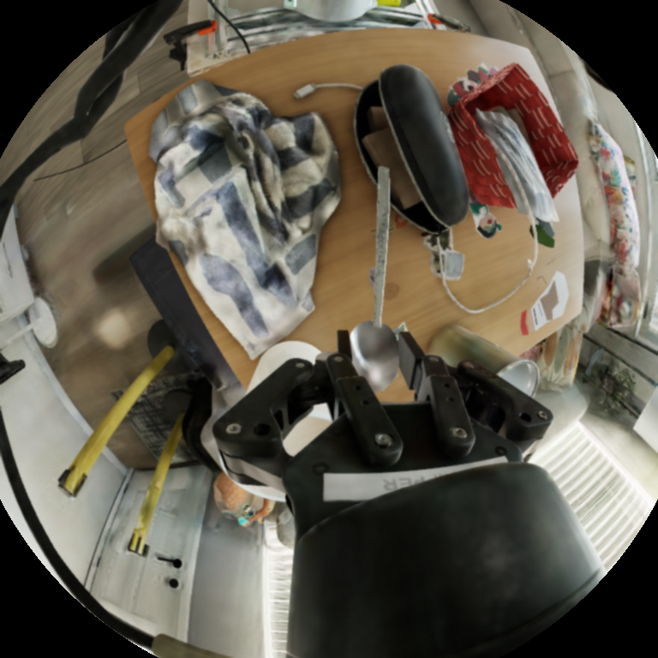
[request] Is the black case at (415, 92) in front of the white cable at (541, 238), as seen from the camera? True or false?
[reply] True
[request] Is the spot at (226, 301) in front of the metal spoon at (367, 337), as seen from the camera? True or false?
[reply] False
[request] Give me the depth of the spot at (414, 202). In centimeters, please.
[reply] 20.1 centimeters
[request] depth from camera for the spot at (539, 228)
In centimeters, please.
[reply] 15.9 centimeters
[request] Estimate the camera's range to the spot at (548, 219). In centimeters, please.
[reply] 15.2 centimeters
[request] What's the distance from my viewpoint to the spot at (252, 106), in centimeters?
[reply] 16.7 centimeters
